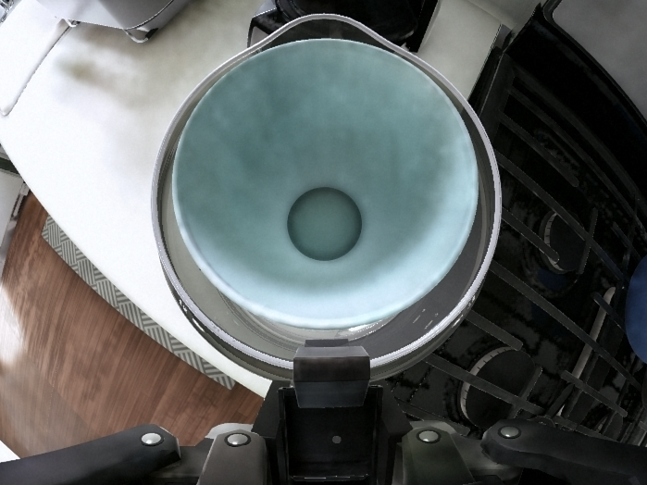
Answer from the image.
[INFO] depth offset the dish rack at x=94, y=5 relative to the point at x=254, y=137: 0.074 metres
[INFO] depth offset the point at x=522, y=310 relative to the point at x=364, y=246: 0.124 metres
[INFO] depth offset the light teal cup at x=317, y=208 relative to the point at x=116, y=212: -0.071 metres
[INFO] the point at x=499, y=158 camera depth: 0.243 metres
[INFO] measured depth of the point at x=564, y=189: 0.306 metres
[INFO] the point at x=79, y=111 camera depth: 0.279 metres
